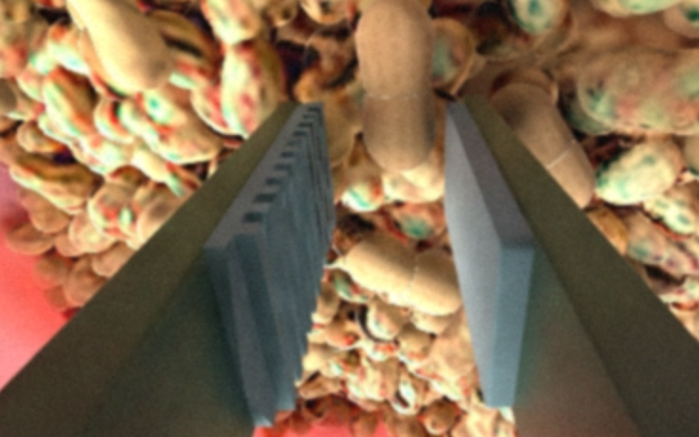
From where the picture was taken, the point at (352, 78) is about 0.085 m away.
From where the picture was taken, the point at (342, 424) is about 0.248 m away.
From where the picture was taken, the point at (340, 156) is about 0.086 m away.
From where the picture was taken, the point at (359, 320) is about 0.143 m away.
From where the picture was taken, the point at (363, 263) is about 0.099 m away.
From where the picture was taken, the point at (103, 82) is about 0.108 m away.
